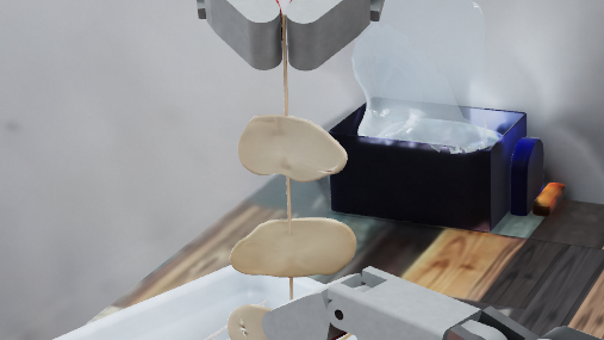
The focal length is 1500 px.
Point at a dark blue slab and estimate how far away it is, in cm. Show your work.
Position in the image: (528, 164)
Edge pixels: (527, 137), (527, 215)
Apparent span = 215 - 137 = 78 px
True span: about 8.1 cm
Distance from the camera = focal length * true span / apparent span = 1500 * 8.1 / 78 = 155.8 cm
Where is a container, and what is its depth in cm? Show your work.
Position in the image: (392, 140)
Edge pixels: (355, 78), (526, 116)
Apparent span = sqrt((526 - 355)^2 + (116 - 78)^2) = 175 px
True span: about 19.1 cm
Distance from the camera = focal length * true span / apparent span = 1500 * 19.1 / 175 = 163.7 cm
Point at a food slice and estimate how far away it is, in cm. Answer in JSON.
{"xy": [279, 141], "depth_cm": 81.4}
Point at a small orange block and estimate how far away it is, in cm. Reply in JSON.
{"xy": [546, 197], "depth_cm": 154.5}
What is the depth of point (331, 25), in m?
0.78
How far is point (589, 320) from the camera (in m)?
1.32
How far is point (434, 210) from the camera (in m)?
1.51
